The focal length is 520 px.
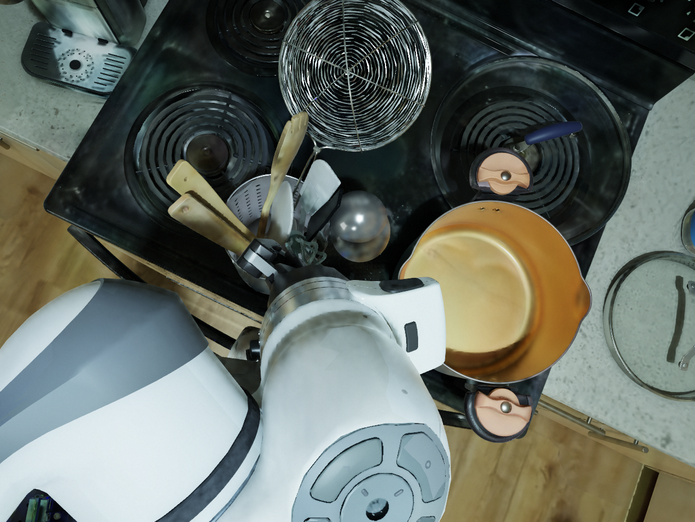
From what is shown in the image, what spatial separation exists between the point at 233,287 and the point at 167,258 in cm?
10.2

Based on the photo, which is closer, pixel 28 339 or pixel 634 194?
pixel 28 339

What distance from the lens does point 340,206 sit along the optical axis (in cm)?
54.7

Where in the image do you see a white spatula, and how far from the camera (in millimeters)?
(315, 194), 564 millimeters

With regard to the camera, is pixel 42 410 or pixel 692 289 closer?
pixel 42 410

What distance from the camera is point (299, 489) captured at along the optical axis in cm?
19.9

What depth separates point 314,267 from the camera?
16.03 inches

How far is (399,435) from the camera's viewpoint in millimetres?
209

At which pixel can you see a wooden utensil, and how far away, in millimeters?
(296,133), 512 millimeters

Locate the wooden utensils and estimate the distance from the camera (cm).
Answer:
[180,212], 47.0 cm

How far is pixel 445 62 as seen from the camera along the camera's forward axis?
0.83 metres

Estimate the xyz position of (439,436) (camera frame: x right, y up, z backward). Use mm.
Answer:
(40, -75, -223)

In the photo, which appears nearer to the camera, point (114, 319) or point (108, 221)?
point (114, 319)

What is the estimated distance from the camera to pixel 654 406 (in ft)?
2.66

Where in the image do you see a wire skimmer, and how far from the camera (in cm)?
(288, 105), 53.8 cm

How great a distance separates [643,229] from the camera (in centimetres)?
85.9

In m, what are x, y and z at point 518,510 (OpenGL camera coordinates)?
(0.530, -0.772, -1.605)

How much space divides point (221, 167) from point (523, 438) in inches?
53.19

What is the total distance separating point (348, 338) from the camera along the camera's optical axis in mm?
262

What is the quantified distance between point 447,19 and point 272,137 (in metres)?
0.34

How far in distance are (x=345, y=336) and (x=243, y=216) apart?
0.46m
